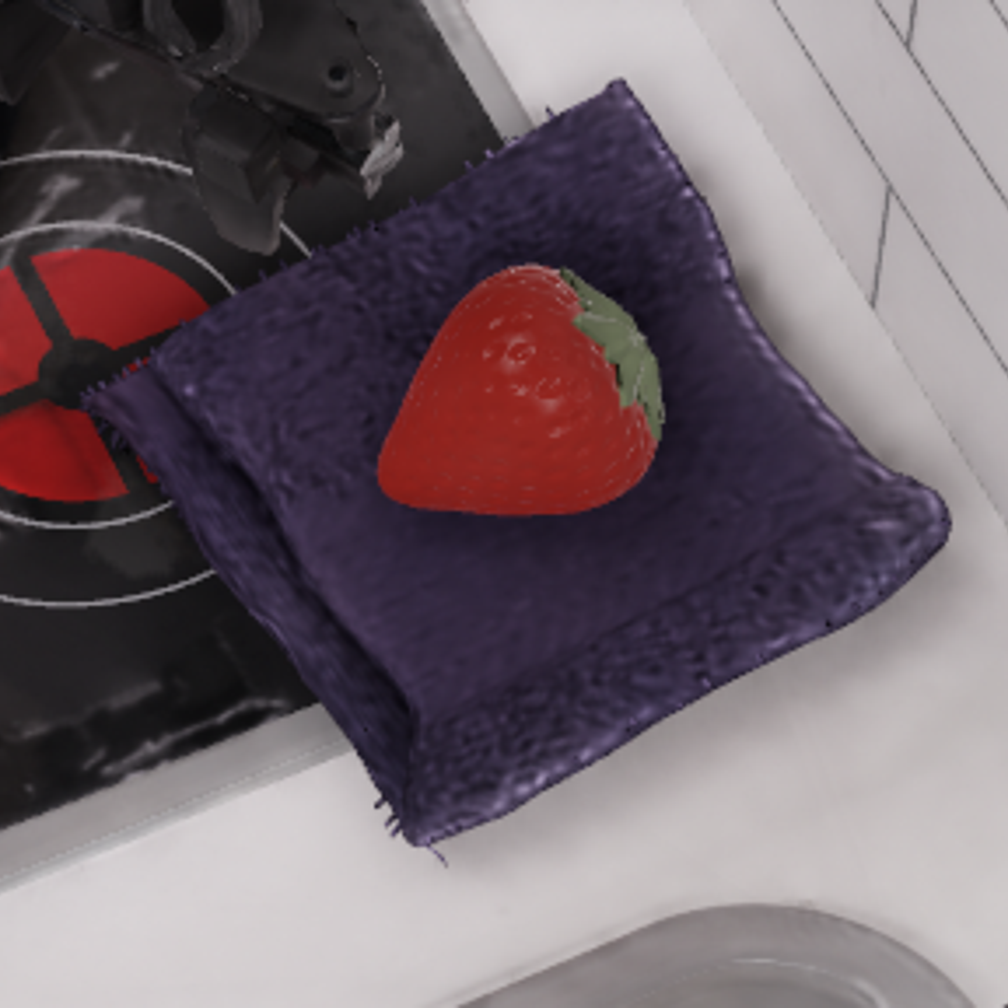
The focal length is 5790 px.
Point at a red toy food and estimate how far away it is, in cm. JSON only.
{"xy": [558, 379], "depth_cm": 91.2}
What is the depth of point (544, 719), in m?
0.919
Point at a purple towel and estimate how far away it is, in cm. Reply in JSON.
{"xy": [579, 659], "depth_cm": 92.5}
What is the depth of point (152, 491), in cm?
95.6
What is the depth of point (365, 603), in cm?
93.0
